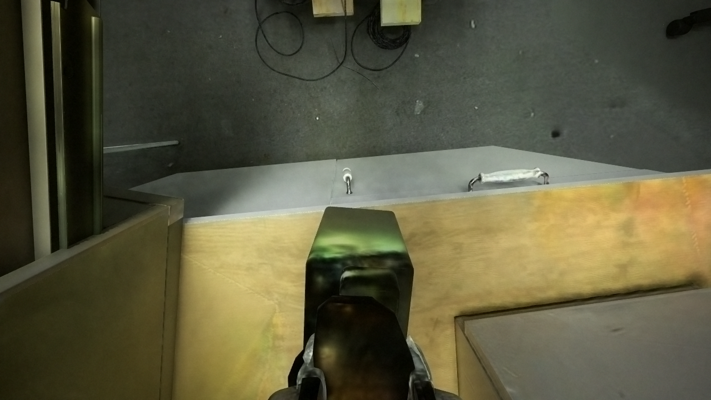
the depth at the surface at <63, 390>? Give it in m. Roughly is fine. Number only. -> 0.27
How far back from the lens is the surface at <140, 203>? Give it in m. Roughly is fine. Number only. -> 0.39
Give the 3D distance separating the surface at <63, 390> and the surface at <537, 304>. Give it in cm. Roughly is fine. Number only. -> 58
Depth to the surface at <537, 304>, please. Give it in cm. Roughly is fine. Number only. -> 49
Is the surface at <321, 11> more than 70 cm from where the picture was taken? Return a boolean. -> True
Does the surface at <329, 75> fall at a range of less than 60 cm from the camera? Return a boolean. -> False
